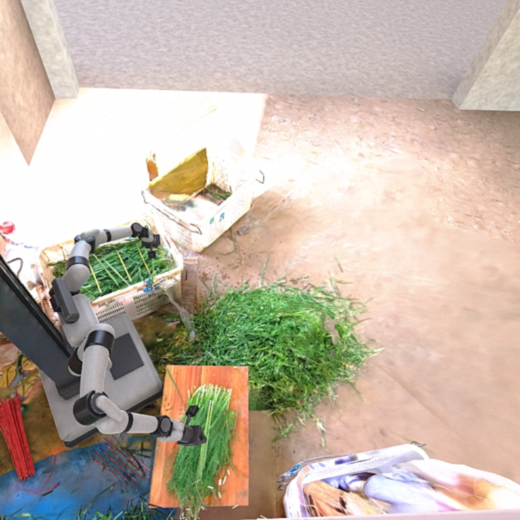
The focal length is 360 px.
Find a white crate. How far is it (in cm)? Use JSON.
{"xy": [198, 225], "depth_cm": 215.8}
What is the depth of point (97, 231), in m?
1.69
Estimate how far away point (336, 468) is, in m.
1.26
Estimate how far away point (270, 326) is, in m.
1.88
